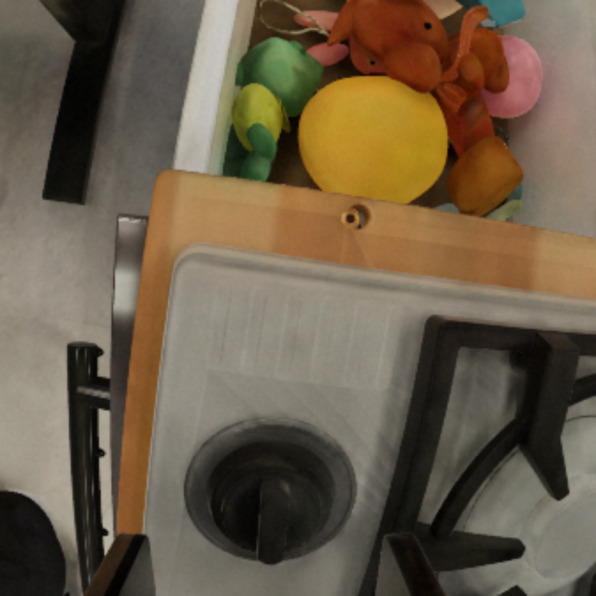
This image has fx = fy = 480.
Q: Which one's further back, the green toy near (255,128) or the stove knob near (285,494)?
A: The green toy lies farther out.
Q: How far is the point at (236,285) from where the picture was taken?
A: Roughly 0.126 m from the viewpoint.
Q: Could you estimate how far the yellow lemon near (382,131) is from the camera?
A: Roughly 0.164 m from the viewpoint.
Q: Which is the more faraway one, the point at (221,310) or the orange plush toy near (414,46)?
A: The orange plush toy near (414,46) is deeper.
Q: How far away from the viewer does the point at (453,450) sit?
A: Roughly 0.136 m from the viewpoint.
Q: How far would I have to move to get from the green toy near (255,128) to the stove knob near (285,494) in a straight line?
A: Around 0.130 m, point to point.
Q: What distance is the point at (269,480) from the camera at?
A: Approximately 0.117 m.
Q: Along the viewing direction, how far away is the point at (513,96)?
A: Somewhere near 0.200 m.
